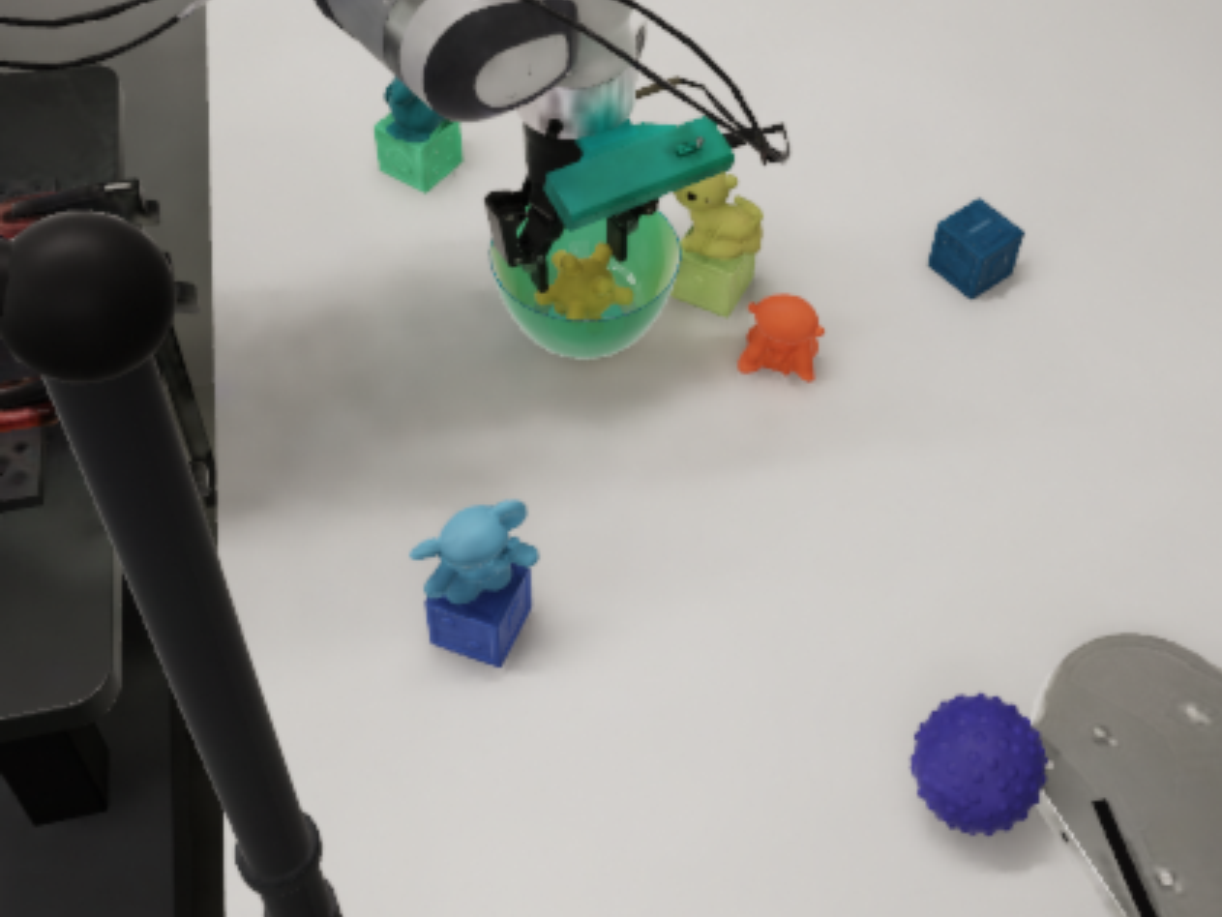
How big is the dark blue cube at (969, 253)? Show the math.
Real size ≈ 7.2 cm
Edge pixels: (948, 280), (1001, 215)
Size in the image = √((1001 - 948)² + (280 - 215)²) = 84 px
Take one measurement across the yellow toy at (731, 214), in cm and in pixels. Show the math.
Real size ≈ 5.5 cm
Edge pixels: (693, 221), (760, 210)
Size in the image = √((760 - 693)² + (221 - 210)²) = 68 px
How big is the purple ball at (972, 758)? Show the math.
Real size ≈ 8.2 cm
Edge pixels: (929, 715), (1027, 813)
Size in the image = √((1027 - 929)² + (813 - 715)²) = 139 px
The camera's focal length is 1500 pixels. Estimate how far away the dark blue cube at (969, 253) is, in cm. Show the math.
Distance = focal length × real size / size in the image = 1500 × 7.2 / 84 = 128.6 cm
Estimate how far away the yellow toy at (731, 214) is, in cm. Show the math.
Distance = focal length × real size / size in the image = 1500 × 5.5 / 68 = 121.3 cm
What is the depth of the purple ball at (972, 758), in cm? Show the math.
Distance = focal length × real size / size in the image = 1500 × 8.2 / 139 = 88.5 cm
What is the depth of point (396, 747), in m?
0.982
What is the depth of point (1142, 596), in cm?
110.7
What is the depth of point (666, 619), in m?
1.062
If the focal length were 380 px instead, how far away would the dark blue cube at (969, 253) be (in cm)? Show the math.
Distance = focal length × real size / size in the image = 380 × 7.2 / 84 = 32.6 cm
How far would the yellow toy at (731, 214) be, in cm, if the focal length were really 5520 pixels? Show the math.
Distance = focal length × real size / size in the image = 5520 × 5.5 / 68 = 446.5 cm
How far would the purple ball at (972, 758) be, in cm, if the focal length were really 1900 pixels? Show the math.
Distance = focal length × real size / size in the image = 1900 × 8.2 / 139 = 112.1 cm
